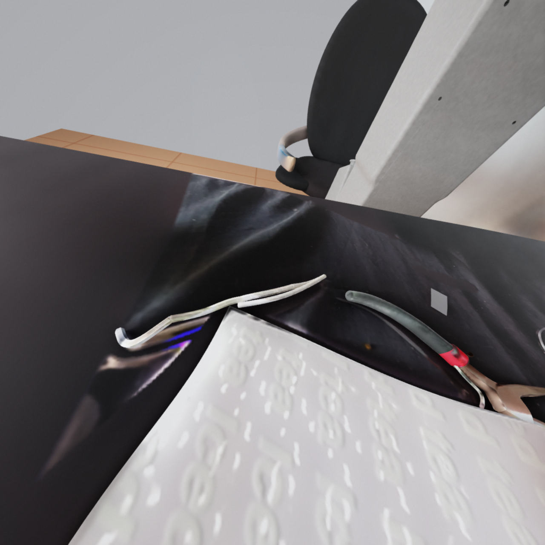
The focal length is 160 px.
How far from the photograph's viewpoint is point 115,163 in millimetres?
145

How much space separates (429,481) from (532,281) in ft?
0.79

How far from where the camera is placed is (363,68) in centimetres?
83.9

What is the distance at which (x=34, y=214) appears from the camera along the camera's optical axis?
0.10m

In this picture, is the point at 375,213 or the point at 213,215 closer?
the point at 213,215

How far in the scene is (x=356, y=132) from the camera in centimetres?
101.2

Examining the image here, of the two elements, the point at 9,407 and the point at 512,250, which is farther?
the point at 512,250

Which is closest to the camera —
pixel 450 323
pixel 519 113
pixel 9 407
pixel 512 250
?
pixel 9 407

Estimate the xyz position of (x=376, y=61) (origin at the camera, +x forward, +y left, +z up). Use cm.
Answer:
(82.4, -54.2, 110.1)

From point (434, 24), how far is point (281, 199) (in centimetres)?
41.0

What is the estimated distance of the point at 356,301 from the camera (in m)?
0.10

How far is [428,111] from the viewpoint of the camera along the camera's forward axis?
0.25 meters

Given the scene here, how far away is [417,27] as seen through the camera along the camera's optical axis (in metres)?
0.74

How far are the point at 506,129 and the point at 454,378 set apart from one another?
1.479 ft

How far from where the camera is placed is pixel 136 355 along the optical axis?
64 millimetres

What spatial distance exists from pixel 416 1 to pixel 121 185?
150.2 cm

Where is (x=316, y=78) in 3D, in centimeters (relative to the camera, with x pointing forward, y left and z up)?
(84.8, -23.7, 104.1)

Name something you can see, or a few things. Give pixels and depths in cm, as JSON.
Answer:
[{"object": "small grey rectangle", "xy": [437, 302], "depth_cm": 11.1}, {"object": "off-white cord", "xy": [122, 338], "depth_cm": 6.2}, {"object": "grey handled pliers", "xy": [507, 395], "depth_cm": 7.7}]
